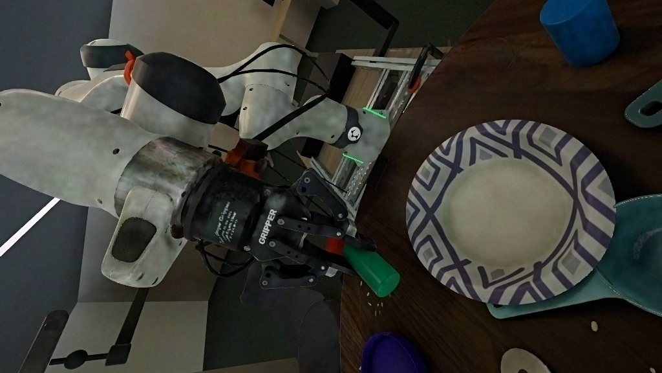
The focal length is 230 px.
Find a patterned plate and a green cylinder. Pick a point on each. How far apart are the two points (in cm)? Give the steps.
Patterned plate: at (499, 190), depth ~ 21.8 cm
Green cylinder: at (373, 276), depth ~ 21.9 cm
Difference in the image plane ~ 14.3 cm
Depth difference = 21.9 - 21.8 = 0.1 cm
Total distance = sqrt(difference in the image plane**2 + depth difference**2) = sqrt(14.3**2 + 0.1**2) = 14.3 cm
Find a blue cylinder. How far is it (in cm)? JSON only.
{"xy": [581, 37], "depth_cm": 16.3}
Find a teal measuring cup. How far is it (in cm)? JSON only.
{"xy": [651, 96], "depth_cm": 14.8}
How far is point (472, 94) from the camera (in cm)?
26.3
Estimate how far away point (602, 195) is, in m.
0.140
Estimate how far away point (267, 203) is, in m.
0.224
